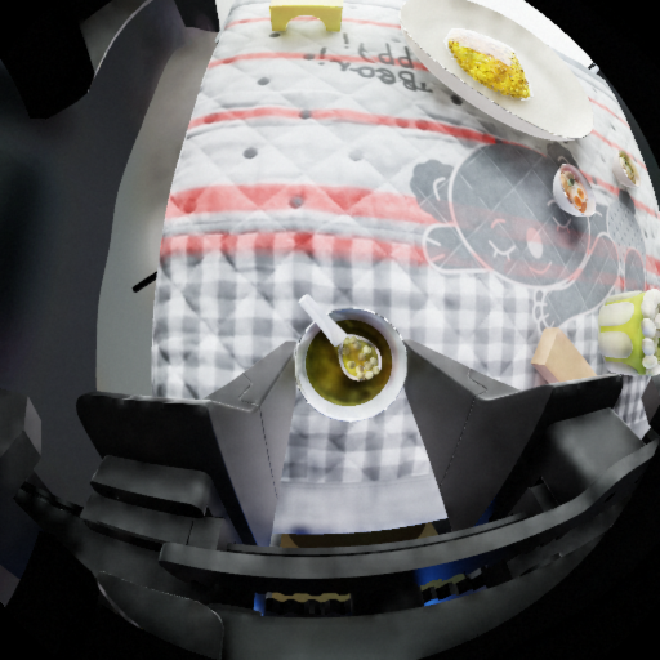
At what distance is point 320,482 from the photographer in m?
0.152

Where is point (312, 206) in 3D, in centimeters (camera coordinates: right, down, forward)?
(-1.0, -6.9, 15.5)

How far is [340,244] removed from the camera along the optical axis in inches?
6.10

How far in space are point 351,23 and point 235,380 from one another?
0.300 m

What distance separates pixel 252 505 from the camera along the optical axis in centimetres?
5.4

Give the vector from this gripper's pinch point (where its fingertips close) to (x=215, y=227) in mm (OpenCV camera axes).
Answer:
(-71, -67, 38)

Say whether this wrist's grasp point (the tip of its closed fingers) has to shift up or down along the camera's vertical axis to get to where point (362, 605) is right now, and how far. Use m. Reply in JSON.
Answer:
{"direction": "down", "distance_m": 0.033}

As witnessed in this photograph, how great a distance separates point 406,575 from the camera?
27mm

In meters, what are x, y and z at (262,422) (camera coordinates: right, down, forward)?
(-0.015, 0.021, 0.063)

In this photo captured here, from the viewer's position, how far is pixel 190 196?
15.2 centimetres

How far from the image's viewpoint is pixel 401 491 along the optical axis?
0.154 meters

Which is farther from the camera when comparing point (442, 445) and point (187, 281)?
point (187, 281)

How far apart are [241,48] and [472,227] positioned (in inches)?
9.14

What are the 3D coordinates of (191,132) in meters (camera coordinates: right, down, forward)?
(-0.094, -0.134, 0.152)

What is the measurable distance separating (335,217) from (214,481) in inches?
5.67

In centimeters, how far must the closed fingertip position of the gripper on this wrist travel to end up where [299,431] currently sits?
6.4

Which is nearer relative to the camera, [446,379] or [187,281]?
[446,379]

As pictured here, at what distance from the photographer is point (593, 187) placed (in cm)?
16.7

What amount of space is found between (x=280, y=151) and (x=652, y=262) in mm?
377

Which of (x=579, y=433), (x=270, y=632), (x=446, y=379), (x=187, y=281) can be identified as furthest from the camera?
(x=187, y=281)

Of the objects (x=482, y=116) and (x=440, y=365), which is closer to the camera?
(x=440, y=365)

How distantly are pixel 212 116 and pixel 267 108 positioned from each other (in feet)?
0.128

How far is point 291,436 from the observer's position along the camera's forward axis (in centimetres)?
15.2

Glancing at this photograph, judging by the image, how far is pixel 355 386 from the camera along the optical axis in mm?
111

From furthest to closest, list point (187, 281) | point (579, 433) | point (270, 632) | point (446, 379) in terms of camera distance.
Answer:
point (187, 281) > point (446, 379) > point (579, 433) > point (270, 632)

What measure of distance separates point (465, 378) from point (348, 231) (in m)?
0.109

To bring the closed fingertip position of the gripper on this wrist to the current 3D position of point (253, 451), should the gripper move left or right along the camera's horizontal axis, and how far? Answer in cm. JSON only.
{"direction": "left", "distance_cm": 2.2}
